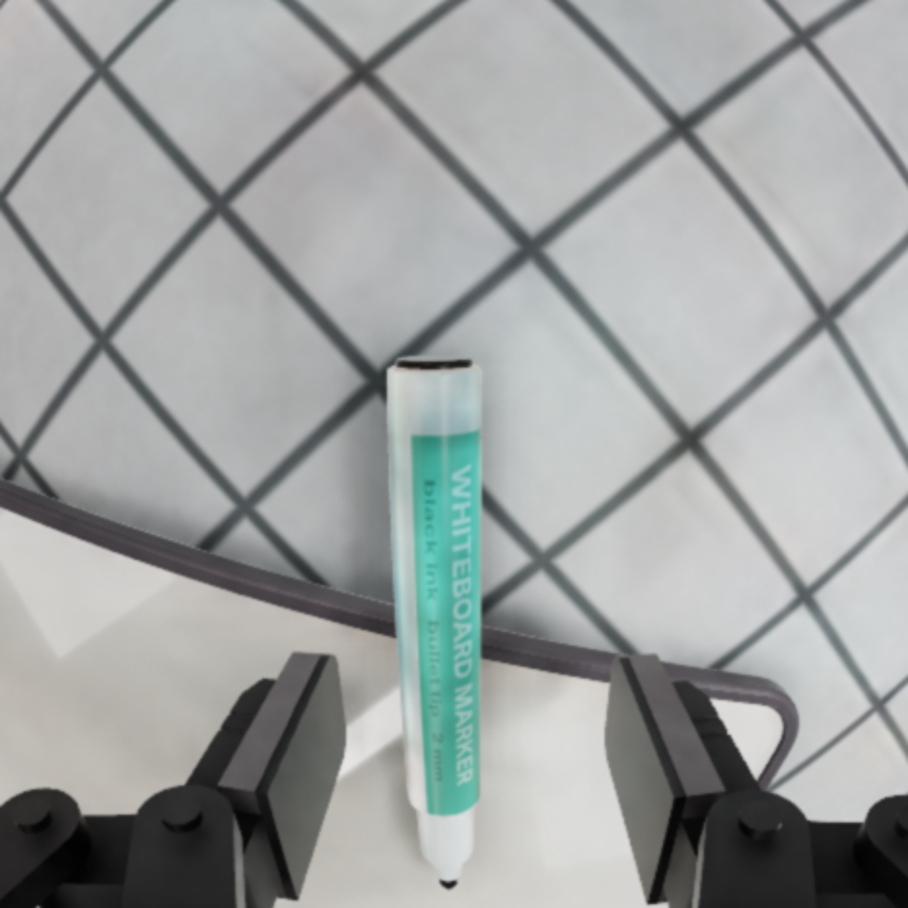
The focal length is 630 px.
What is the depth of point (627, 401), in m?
0.12
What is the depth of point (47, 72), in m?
0.10
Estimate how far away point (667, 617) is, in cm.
12.5
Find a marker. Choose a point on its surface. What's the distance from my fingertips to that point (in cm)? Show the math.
Where the fingertips would meet: pixel (474, 716), depth ≈ 9.7 cm
Marker: pixel (442, 444), depth ≈ 9.4 cm
Forward = object depth - fingertip depth = 9.4 - 9.7 = -0.3 cm
Right of the fingertips ≈ -0.5 cm
Down from the fingertips ≈ -4.5 cm
Straight-line distance = sqrt(forward^2 + right^2 + down^2) = sqrt((-0.3)^2 + (-0.5)^2 + (-4.5)^2) = 4.5 cm
